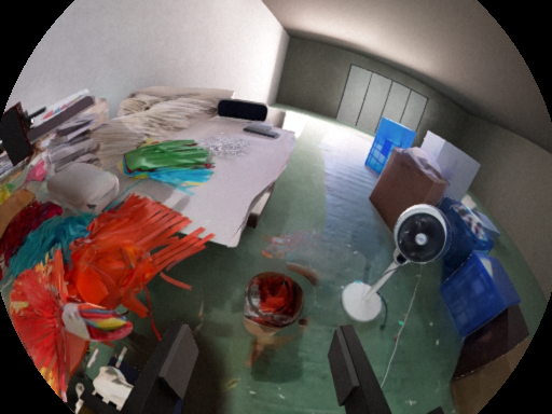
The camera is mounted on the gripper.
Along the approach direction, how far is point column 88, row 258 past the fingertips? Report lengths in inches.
4.3 inches forward.

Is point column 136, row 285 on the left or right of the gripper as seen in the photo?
Left, judging by the image.

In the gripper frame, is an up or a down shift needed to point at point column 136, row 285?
Move the gripper down.

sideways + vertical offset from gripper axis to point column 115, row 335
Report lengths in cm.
Move 18.4 centimeters left and 9.0 centimeters down.

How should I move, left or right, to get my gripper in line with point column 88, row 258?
For point column 88, row 258, it's left.

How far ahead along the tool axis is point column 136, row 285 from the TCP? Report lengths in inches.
4.6 inches in the pointing direction.

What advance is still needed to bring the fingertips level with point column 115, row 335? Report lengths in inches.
Close to 1.4 inches.

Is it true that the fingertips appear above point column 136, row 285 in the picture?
No.

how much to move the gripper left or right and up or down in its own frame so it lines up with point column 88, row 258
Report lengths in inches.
Move 11.1 inches left and 1.2 inches down.

